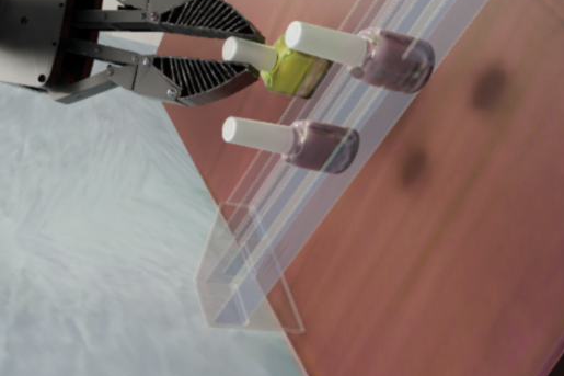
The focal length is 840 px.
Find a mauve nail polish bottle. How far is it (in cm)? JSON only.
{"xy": [377, 67], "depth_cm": 45.7}
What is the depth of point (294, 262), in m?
0.652
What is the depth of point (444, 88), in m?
0.546
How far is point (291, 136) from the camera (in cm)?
49.9
